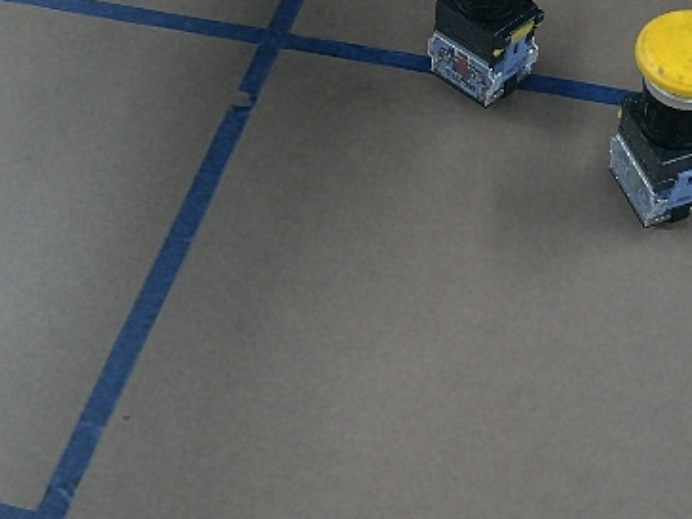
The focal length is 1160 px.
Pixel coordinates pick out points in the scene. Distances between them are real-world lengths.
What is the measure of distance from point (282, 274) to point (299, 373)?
4.5 cm

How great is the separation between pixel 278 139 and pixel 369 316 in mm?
97

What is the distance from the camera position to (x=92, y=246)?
45.7 cm

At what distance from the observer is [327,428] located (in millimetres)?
404

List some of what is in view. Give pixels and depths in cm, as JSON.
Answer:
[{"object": "yellow button", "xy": [677, 67], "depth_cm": 38.5}]

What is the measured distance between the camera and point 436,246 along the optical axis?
44.7cm

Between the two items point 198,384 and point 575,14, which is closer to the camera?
point 198,384

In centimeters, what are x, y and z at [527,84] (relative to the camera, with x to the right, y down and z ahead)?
(7.7, -7.4, 49.5)

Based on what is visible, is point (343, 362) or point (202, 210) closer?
point (343, 362)

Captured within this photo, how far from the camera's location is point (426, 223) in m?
0.454

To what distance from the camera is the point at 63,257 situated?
45.5cm

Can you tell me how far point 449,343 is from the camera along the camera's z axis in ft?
1.382

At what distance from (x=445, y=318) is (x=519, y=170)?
78 mm

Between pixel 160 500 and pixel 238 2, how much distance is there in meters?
0.245

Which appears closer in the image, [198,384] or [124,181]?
[198,384]

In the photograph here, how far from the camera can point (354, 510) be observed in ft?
1.263

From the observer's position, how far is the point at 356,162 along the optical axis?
47.5cm

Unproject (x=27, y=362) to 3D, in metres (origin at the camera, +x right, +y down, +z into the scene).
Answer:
(-0.116, 0.037, 0.428)
